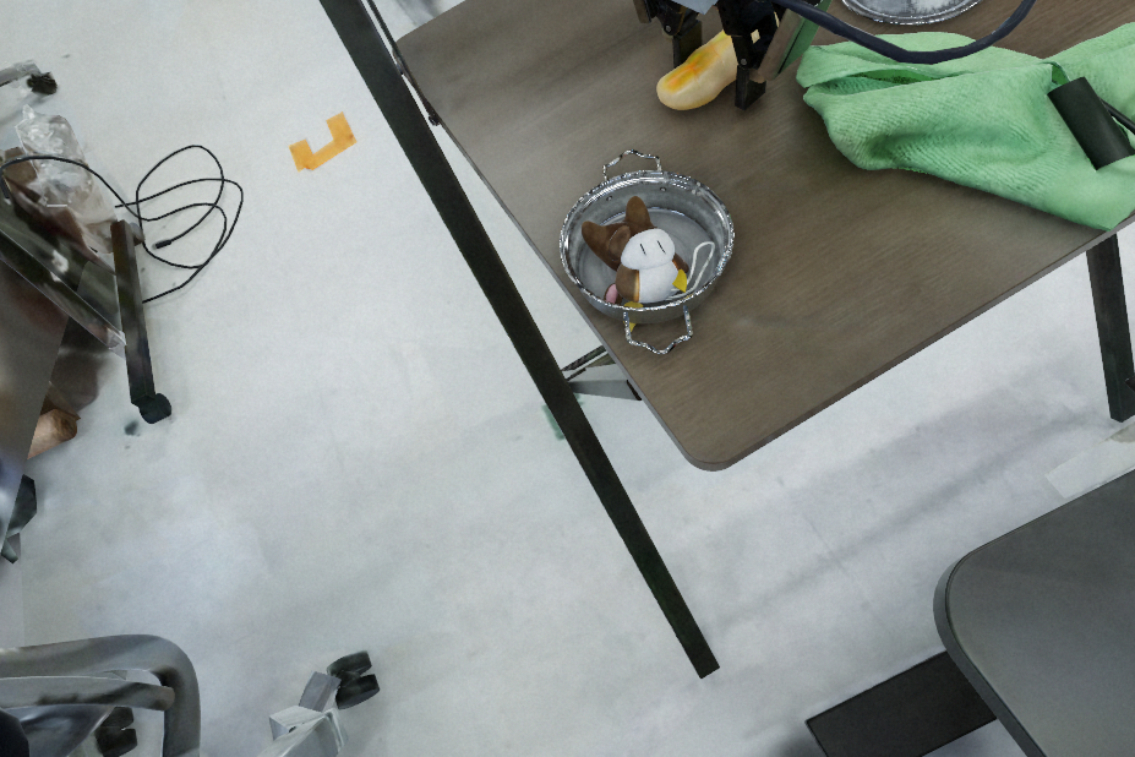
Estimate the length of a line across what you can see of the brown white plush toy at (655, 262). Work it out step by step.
Physical span ≈ 6.7 cm
Endpoints: (632, 196), (669, 300)
Span in the image = √((669 - 632)² + (300 - 196)²) = 110 px
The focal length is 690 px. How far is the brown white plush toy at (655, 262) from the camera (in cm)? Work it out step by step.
Depth = focal length · physical span / span in the image = 690 · 6.7 / 110 = 42.0 cm
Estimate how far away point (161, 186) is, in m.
1.69
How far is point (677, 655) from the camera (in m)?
0.94
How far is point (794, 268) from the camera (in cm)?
40.6
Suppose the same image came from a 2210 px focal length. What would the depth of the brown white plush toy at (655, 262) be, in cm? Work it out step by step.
Depth = focal length · physical span / span in the image = 2210 · 6.7 / 110 = 134.6 cm
